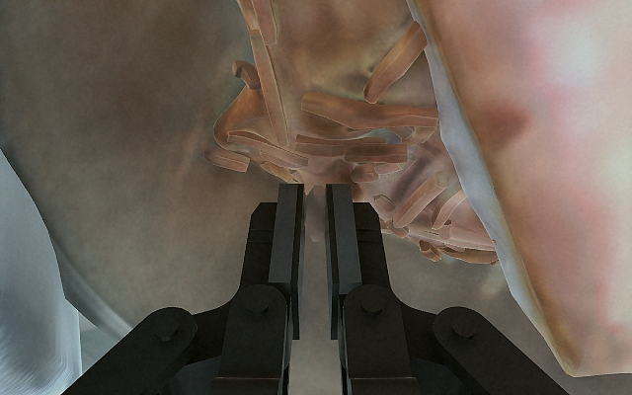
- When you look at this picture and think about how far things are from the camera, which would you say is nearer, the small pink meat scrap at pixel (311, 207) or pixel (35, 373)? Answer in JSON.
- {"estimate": "pixel (35, 373)"}
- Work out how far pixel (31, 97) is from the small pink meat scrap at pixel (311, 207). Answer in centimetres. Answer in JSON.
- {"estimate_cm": 7.3}
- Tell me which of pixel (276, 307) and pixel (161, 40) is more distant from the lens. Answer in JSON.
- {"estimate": "pixel (161, 40)"}
